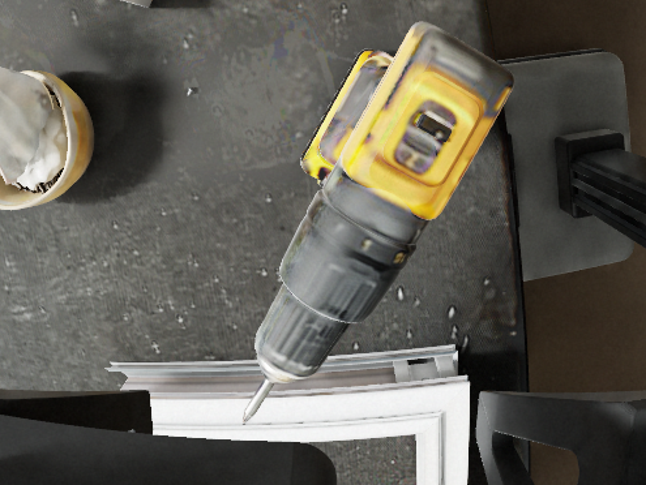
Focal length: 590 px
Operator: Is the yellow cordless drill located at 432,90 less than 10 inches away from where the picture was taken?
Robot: Yes
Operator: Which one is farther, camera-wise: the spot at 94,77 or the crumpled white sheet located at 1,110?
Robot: The spot at 94,77
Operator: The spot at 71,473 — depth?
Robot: 68 millimetres
